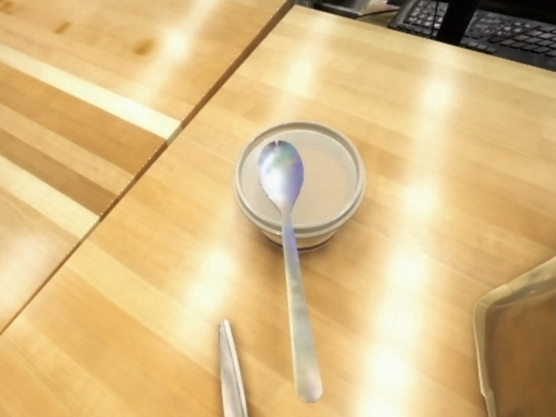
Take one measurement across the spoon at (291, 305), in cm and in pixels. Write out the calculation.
Actual size ≈ 15.8 cm
Endpoints: (278, 141), (299, 398)
Size in pixels = sqrt((299 - 278)^2 + (398 - 141)^2) = 258 px
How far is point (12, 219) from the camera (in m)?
0.322
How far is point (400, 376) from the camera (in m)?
0.218
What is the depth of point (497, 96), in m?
0.321
